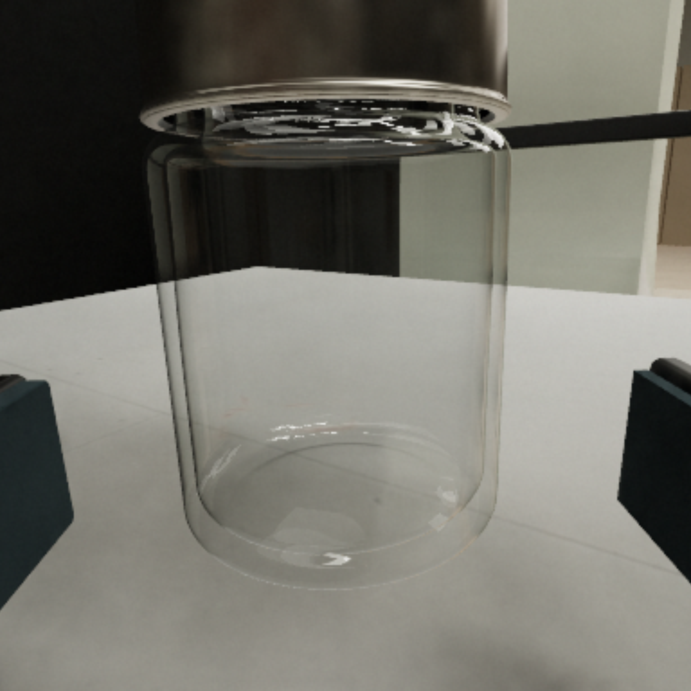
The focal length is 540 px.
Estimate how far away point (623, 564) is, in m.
0.11
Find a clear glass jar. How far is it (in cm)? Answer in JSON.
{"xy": [360, 367], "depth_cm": 8.9}
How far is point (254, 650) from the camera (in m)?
0.09
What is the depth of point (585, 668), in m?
0.09
